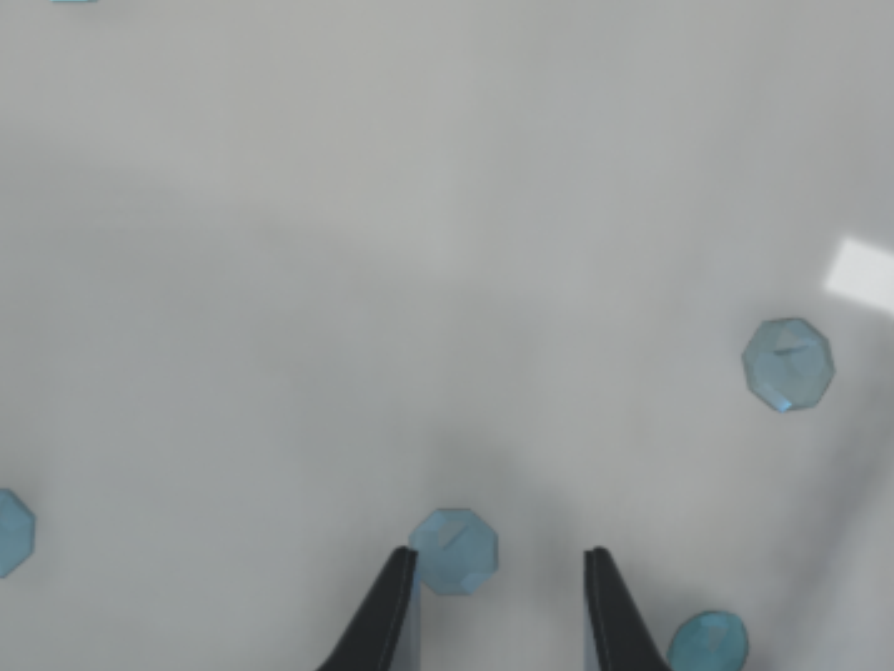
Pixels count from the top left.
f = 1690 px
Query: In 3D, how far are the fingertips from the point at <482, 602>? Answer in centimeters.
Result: 0.8
